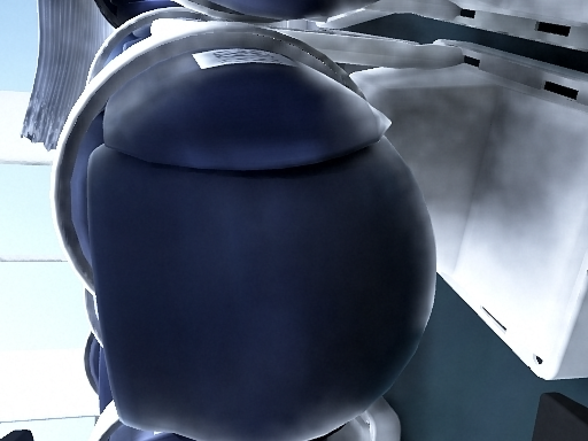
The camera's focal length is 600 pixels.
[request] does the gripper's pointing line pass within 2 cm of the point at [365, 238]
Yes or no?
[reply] no
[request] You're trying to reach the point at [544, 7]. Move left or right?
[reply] right
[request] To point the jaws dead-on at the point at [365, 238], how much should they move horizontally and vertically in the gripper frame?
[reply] right 1.7 cm and up 2.5 cm
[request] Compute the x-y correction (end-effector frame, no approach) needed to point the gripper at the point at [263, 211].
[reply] left 0.4 cm and up 3.2 cm
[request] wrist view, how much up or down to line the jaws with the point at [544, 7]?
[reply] up 6.0 cm
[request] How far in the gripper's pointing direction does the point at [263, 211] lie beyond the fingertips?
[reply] 2.8 cm
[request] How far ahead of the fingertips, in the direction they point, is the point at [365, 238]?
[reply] 3.0 cm
